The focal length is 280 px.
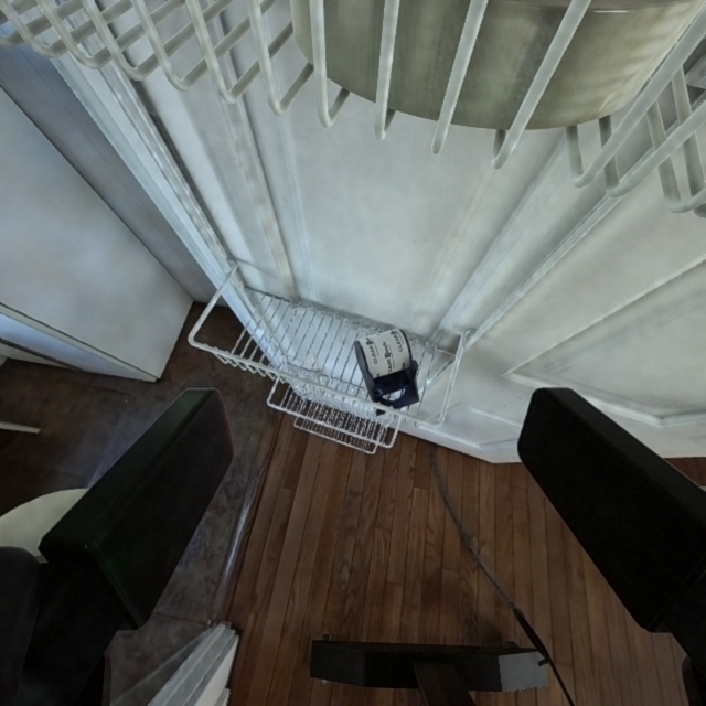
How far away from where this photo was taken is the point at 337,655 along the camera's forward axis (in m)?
0.730

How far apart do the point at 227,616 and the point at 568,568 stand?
1.096 meters

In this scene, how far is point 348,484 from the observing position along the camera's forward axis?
101.4 centimetres

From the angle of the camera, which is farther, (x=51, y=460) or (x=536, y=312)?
(x=51, y=460)

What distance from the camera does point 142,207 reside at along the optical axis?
801mm

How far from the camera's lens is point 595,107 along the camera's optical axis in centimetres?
6.4

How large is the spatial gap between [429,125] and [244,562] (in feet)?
3.845

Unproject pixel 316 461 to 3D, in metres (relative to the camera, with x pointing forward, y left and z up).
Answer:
(1.040, 0.135, -0.398)

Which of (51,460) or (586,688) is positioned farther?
(51,460)

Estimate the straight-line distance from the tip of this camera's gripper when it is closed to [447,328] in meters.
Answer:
0.290

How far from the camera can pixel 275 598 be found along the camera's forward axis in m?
0.884

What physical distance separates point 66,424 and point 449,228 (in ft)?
4.775

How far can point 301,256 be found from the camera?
12.76 inches

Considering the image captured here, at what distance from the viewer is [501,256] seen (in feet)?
0.746

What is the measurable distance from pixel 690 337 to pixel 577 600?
1.125 metres

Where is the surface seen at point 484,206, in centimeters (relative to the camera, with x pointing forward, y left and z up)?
(20.3, -9.4, 10.4)

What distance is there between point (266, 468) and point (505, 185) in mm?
1071

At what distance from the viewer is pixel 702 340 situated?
9.36 inches

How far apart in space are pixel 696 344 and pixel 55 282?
1154 millimetres

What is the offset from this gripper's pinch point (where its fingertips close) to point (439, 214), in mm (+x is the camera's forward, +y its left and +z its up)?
(133, -59, 118)

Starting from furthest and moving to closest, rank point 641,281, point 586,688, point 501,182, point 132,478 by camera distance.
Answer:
point 586,688 → point 641,281 → point 501,182 → point 132,478

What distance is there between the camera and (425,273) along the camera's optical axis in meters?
0.274

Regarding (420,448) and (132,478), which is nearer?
(132,478)

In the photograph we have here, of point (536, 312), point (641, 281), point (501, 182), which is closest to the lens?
point (501, 182)

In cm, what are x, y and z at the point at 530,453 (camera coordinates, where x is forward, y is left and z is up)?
(7.0, -4.3, -2.5)

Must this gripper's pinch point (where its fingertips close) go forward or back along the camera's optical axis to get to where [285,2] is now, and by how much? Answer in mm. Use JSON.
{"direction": "forward", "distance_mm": 58}

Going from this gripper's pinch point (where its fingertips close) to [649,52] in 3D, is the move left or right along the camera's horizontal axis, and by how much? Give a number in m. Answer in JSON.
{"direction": "right", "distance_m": 0.054}
